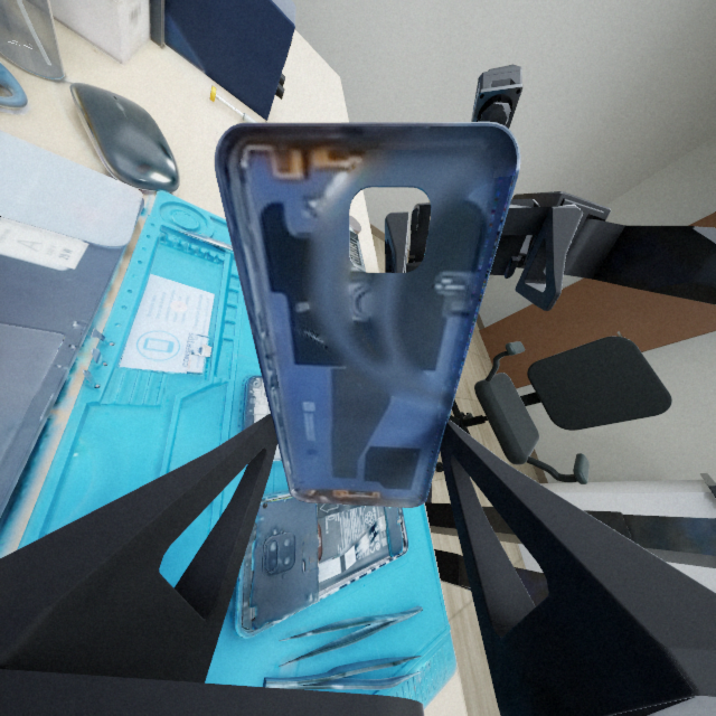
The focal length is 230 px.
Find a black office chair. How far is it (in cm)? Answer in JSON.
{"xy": [575, 384], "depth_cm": 130.0}
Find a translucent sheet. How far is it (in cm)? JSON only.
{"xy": [75, 196], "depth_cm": 17.6}
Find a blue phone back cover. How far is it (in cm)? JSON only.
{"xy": [360, 333], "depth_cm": 8.4}
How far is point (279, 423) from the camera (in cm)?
10.6
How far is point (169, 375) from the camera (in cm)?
17.8
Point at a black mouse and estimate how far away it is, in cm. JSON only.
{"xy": [140, 152], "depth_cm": 21.6}
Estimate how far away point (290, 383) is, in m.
0.096
